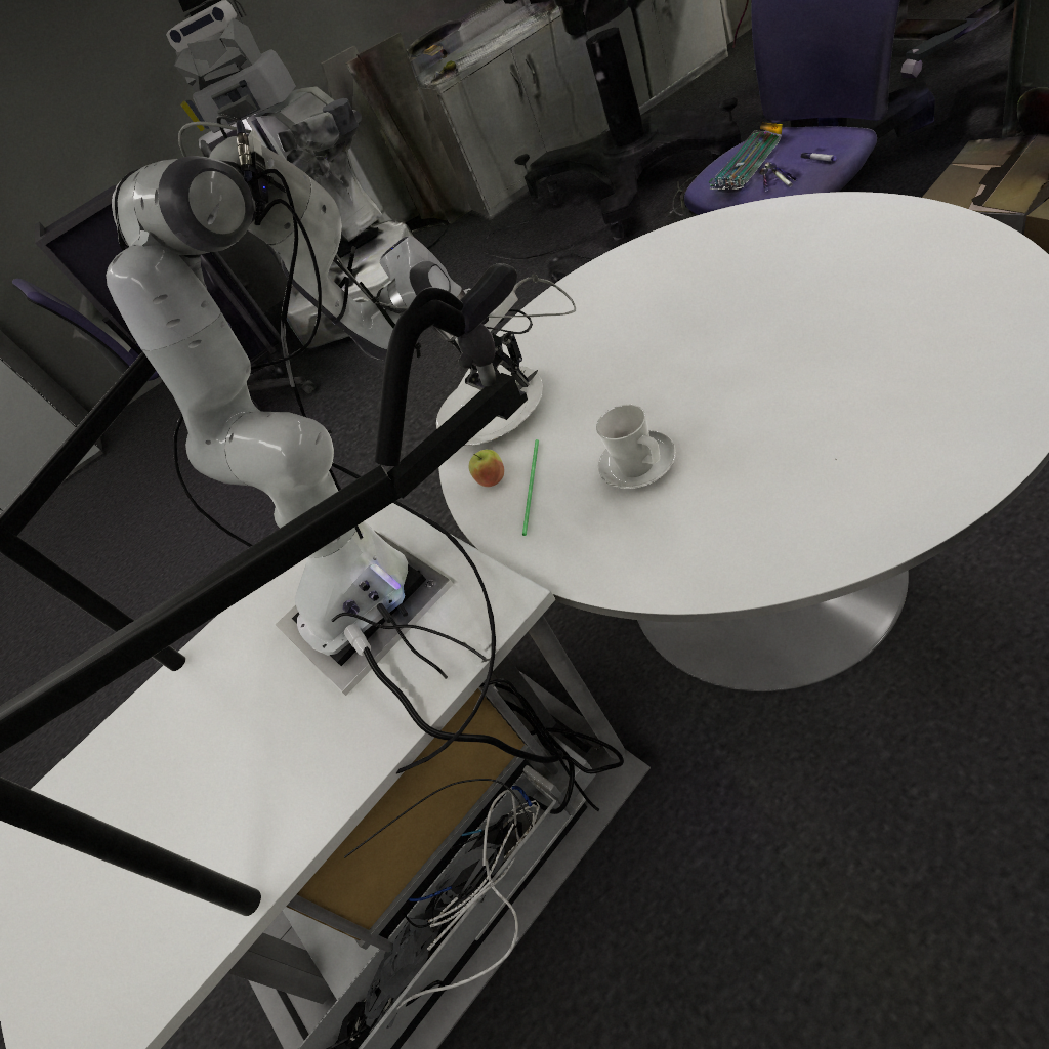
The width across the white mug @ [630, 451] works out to seventy-five millimetres.
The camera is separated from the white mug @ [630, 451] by one thousand one hundred ninety-nine millimetres.
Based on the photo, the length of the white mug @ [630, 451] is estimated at one hundred twenty-eight millimetres.
